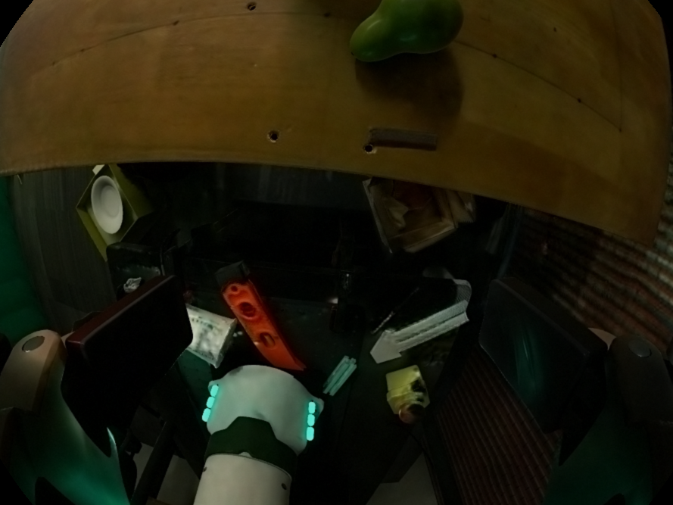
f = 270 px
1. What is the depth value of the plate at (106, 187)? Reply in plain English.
The plate at (106, 187) has a depth from the camera of 789 millimetres.
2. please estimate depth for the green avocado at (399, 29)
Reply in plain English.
From the viewpoint of this photo, the green avocado at (399, 29) is 145 millimetres away.
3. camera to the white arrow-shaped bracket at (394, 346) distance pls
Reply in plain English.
In camera coordinates, the white arrow-shaped bracket at (394, 346) has a depth of 402 millimetres.
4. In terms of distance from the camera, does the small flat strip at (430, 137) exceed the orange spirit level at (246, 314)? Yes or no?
No
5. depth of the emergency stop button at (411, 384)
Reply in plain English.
The camera sees the emergency stop button at (411, 384) at a depth of 377 millimetres.
